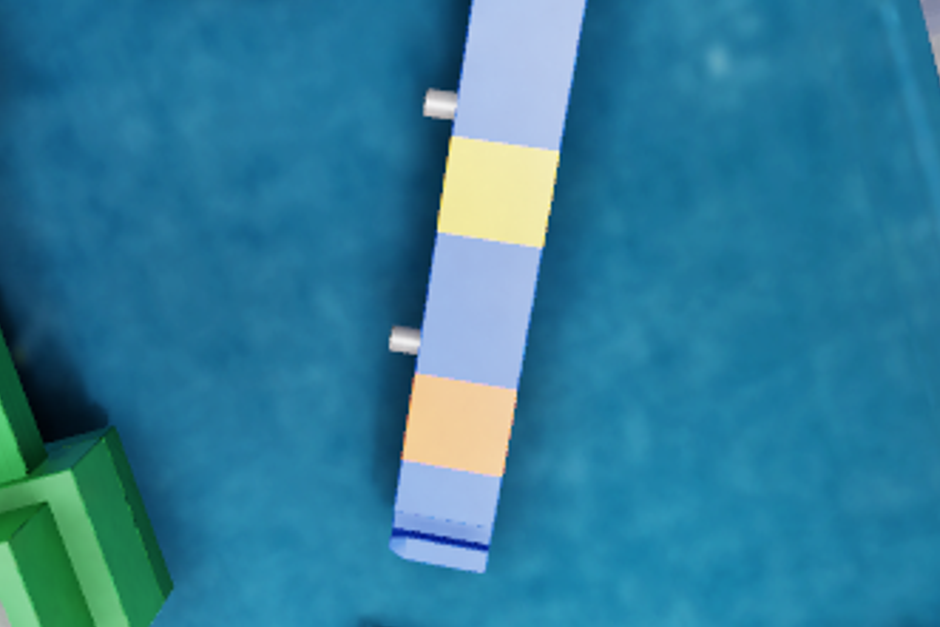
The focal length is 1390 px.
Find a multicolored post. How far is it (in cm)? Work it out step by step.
Position in the image: (501, 256)
Opposite edges: (423, 114), (561, 138)
Size in pixels = sqrt((561 - 423)**2 + (138 - 114)**2) = 140 px
Actual size ~ 2.6 cm
Depth = focal length * actual size / size in pixels = 1390 * 2.6 / 140 = 25.8 cm
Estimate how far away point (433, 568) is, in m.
0.302
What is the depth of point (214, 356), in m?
0.298
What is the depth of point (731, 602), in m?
0.293
